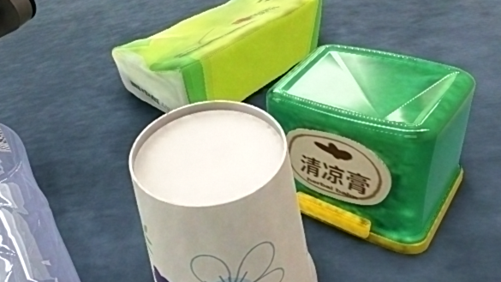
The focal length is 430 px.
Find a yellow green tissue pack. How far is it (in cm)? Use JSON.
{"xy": [267, 48], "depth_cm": 31.7}
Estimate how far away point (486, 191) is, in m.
0.233
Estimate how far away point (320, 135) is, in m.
0.205
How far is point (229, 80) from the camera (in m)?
0.308
